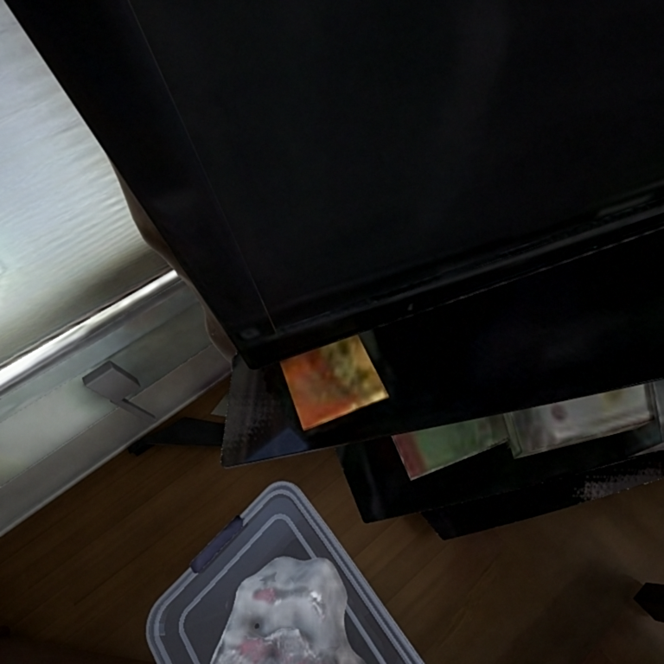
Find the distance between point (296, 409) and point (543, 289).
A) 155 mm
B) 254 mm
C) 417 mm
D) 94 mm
C) 417 mm
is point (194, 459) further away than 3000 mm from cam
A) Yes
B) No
B) No
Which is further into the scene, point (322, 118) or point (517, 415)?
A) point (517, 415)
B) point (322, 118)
A) point (517, 415)
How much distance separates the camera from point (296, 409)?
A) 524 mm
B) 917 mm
A) 524 mm
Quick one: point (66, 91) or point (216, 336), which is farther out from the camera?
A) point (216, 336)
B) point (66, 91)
A) point (216, 336)
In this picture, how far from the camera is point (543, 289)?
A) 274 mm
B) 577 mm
B) 577 mm
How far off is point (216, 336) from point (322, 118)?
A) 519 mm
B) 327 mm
A) 519 mm
